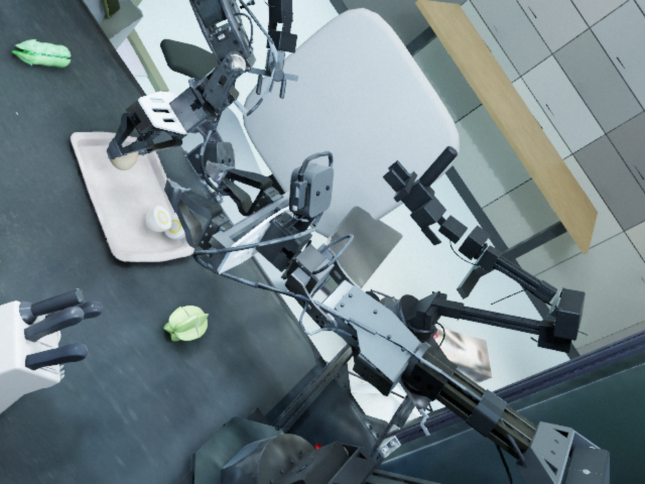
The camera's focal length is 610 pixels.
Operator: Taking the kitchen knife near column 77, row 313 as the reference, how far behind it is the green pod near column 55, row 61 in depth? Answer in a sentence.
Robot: Measured from the camera, the green pod near column 55, row 61 sits behind the kitchen knife near column 77, row 313 by 36.2 cm.
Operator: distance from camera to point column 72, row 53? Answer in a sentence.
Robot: Point column 72, row 53 appears at a camera distance of 100.5 cm.
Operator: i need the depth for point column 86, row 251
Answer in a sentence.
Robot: In this image, the depth of point column 86, row 251 is roughly 83.8 cm.
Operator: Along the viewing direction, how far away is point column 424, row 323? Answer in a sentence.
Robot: The range from the camera to point column 424, row 323 is 114.6 cm.
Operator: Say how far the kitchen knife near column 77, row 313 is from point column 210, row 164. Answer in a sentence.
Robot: The actual distance between the kitchen knife near column 77, row 313 and point column 210, row 164 is close to 23.0 cm.
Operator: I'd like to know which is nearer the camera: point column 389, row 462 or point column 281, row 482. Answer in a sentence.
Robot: Checking point column 389, row 462 against point column 281, row 482, the one with less depth is point column 281, row 482.
